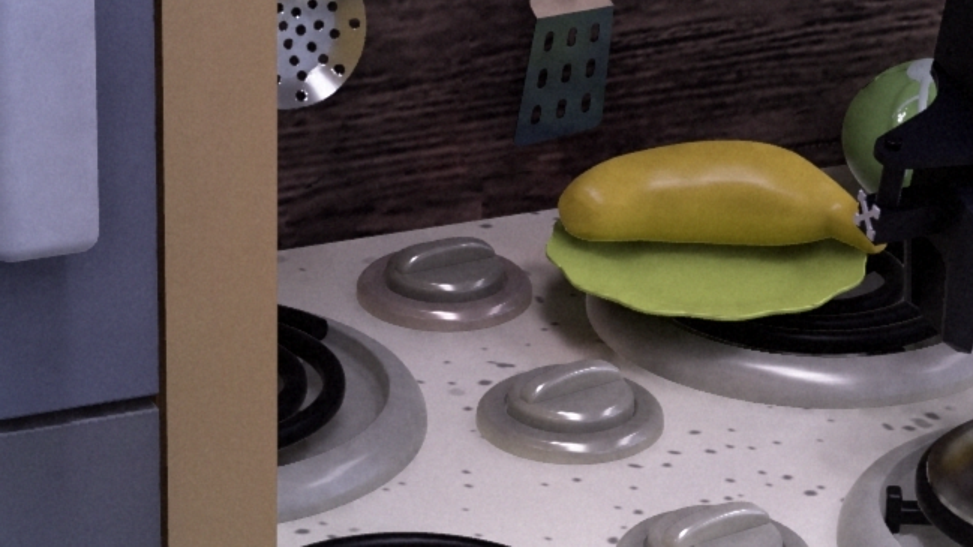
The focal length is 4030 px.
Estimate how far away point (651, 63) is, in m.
1.324
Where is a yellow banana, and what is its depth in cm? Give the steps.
Pixel: (741, 191)
Opposite edges: (568, 186), (852, 198)
Span in pixels = √((852 − 568)² + (198 − 186)²) = 284 px
Actual span ≈ 8.7 cm
Distance = focal length × actual span ÷ span in pixels = 4030 × 8.7 ÷ 284 = 123.5 cm
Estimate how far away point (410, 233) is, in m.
1.307
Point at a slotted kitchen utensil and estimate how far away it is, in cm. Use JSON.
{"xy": [550, 14], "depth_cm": 127.4}
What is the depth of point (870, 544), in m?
1.096
